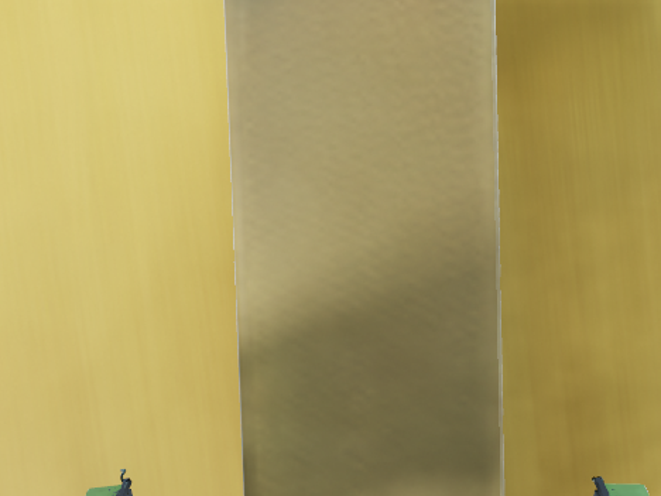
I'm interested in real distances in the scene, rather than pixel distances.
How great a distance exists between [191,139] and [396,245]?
0.14 metres

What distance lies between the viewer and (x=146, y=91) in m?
0.26

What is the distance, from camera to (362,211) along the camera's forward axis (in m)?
0.14

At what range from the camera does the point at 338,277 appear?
143 mm

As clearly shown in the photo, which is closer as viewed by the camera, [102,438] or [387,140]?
[387,140]

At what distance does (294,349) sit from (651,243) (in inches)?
6.52

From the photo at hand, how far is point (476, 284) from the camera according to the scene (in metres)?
0.14

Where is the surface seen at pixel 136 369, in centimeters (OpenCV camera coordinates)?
(-6.6, 4.1, 26.3)

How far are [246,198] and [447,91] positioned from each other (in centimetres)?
4.2

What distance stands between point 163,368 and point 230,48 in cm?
15.1

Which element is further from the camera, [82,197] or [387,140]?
[82,197]

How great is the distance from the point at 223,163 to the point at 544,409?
0.14 metres

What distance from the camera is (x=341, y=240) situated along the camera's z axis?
0.469 feet

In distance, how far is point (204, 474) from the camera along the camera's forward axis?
0.869 feet

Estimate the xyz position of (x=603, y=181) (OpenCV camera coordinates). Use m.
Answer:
(0.092, -0.022, 0.260)

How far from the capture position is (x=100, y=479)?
0.869ft

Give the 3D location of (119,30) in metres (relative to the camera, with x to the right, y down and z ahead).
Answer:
(-0.070, -0.072, 0.257)

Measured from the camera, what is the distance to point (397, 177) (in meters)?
0.14

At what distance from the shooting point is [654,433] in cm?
26.4

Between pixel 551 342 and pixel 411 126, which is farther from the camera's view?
pixel 551 342

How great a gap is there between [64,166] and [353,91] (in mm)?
151
